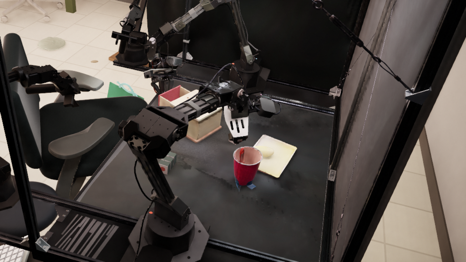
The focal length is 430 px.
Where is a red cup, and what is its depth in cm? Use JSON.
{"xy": [244, 178], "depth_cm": 141.1}
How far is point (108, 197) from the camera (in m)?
1.328
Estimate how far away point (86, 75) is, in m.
2.048
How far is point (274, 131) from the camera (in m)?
1.719
